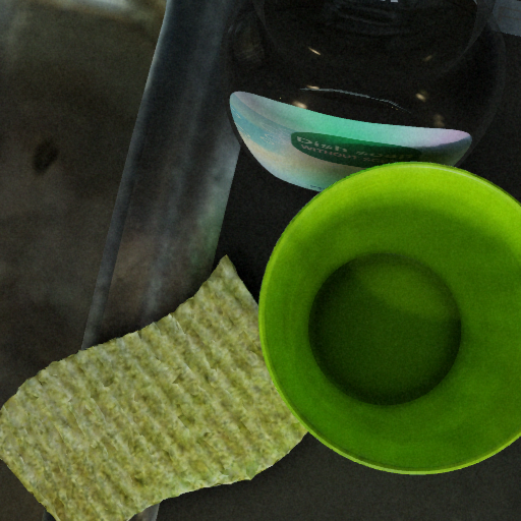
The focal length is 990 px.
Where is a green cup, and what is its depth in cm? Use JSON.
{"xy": [358, 301], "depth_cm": 38.2}
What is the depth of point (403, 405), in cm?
37.1
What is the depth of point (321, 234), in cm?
31.2
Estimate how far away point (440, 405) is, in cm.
34.5
